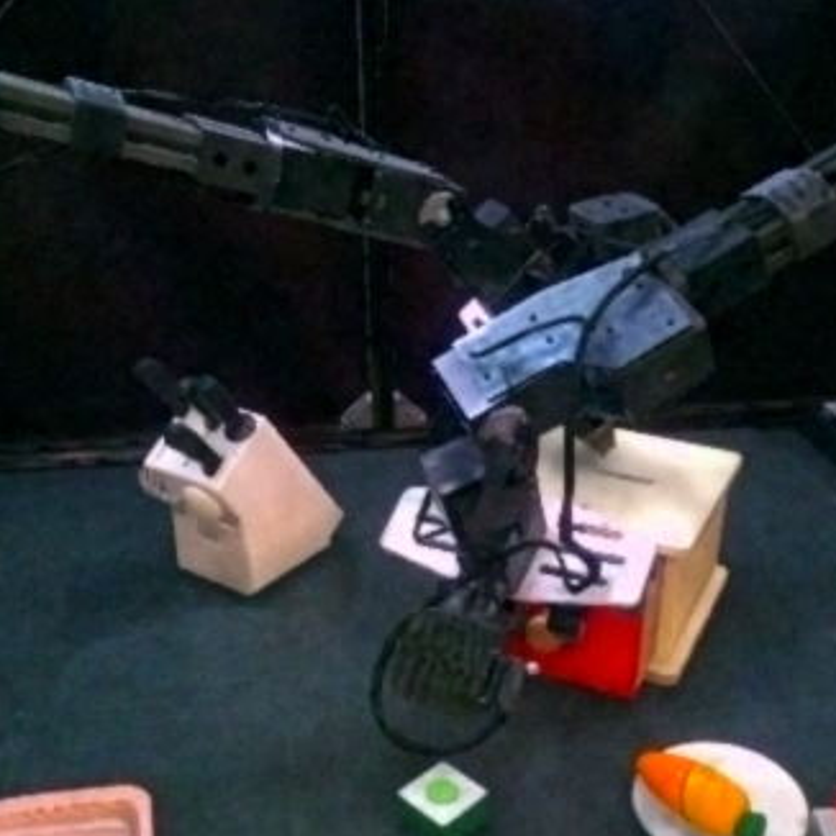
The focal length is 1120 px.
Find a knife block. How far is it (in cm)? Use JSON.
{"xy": [242, 488], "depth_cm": 77.4}
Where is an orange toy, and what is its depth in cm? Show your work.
Position in the image: (719, 798)
Edge pixels: (684, 788), (766, 829)
Size in pixels = sqrt((766 - 684)**2 + (829 - 788)**2) = 92 px
Physical size ~ 4.8 cm
Depth = focal length * physical size / size in pixels = 1120 * 4.8 / 92 = 58.4 cm
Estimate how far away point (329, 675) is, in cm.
74.6
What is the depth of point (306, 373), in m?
1.014
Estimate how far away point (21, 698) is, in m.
0.714
